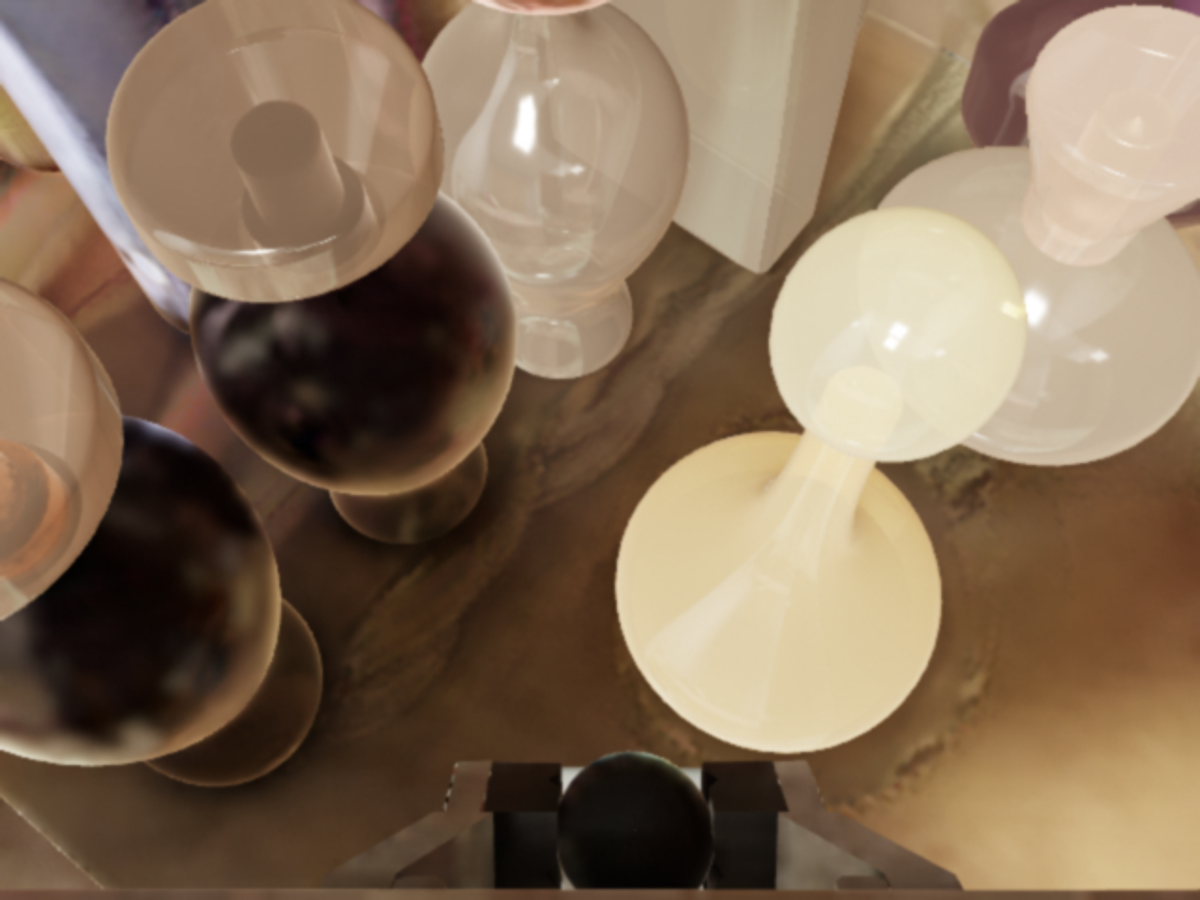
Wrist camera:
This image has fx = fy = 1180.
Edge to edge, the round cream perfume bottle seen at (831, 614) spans 7.1 cm.
